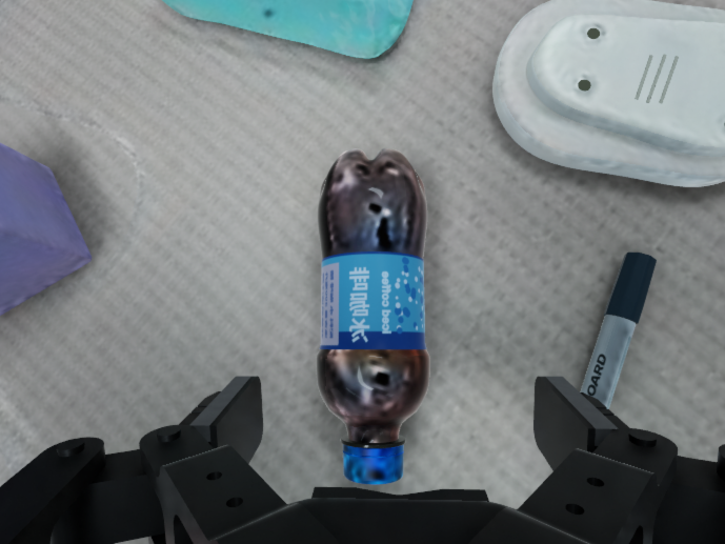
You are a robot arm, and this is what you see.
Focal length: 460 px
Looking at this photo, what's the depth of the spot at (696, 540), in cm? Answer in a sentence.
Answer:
In camera coordinates, the spot at (696, 540) has a depth of 8.8 centimeters.
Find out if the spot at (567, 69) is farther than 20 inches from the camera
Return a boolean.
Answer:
False
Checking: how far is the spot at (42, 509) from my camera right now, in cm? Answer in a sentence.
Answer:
Looking through the camera, the spot at (42, 509) is about 7.6 centimeters away.
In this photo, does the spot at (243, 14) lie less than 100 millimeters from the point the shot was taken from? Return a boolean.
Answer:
False
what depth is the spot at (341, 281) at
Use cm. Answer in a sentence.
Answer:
Seen from the camera, the spot at (341, 281) lies at a depth of 21.0 centimeters.
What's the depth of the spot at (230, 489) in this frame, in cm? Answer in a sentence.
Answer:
The camera is separated from the spot at (230, 489) by 7.2 centimeters.
